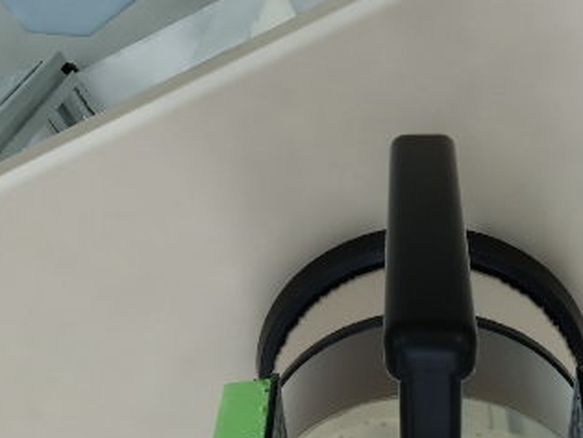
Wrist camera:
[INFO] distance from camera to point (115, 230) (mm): 297
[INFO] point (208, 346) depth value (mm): 313
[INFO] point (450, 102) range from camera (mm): 269
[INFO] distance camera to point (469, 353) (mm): 160
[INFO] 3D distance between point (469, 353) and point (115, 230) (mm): 160
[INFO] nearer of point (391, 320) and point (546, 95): point (391, 320)
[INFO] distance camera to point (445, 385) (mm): 163
